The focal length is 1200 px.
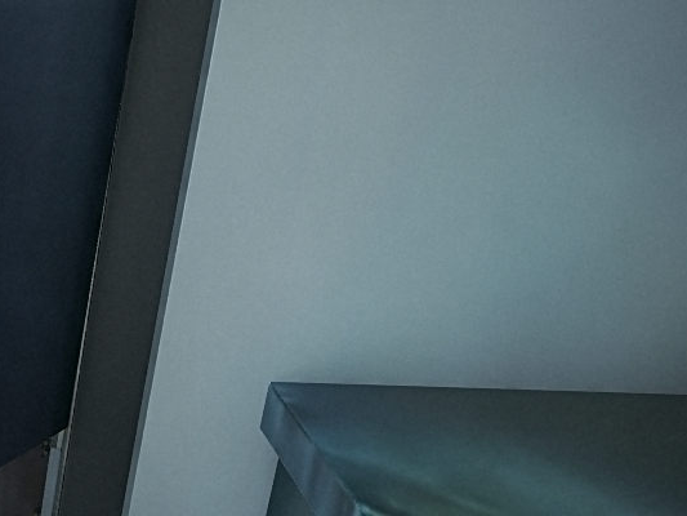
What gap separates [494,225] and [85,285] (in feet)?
0.999

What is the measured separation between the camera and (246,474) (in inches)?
35.26

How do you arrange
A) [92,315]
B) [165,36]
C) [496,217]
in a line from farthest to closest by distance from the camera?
1. [496,217]
2. [92,315]
3. [165,36]

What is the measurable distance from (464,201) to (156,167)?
0.745 feet

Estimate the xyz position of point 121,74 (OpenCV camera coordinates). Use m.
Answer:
(-0.140, -0.116, 0.757)

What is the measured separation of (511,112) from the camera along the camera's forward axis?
0.869 metres

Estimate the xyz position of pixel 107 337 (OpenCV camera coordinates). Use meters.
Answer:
(-0.166, 0.056, 0.844)

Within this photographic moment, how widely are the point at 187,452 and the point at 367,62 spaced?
307 millimetres

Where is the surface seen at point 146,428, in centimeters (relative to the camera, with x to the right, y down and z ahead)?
(-14.0, 12.1, 85.0)

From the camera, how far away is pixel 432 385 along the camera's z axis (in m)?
0.930

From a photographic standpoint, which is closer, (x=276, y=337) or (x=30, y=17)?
(x=30, y=17)

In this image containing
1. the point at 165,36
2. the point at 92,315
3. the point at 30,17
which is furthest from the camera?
the point at 92,315

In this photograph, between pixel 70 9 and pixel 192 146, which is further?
pixel 192 146

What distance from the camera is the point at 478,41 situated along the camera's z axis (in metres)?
0.839

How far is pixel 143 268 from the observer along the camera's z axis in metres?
0.835

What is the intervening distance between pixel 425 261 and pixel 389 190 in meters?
0.066

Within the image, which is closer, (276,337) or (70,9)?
(70,9)

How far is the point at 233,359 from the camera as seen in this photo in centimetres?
85.6

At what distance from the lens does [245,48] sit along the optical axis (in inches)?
30.59

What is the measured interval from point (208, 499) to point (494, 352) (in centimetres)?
24.8

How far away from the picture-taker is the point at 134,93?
78.8cm

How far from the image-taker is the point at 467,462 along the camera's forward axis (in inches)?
32.10

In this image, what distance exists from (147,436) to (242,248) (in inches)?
6.01
